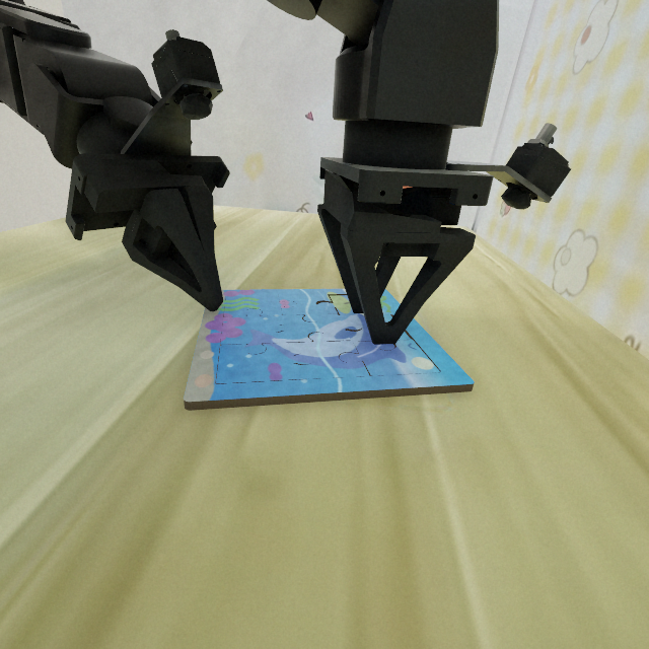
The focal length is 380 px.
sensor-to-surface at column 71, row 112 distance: 0.243 m
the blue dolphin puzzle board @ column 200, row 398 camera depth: 0.175 m
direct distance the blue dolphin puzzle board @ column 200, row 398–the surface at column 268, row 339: 0.065 m
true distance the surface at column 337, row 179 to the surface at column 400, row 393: 0.120 m
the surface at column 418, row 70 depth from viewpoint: 0.161 m
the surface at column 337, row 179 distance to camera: 0.209 m
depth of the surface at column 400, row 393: 0.193 m
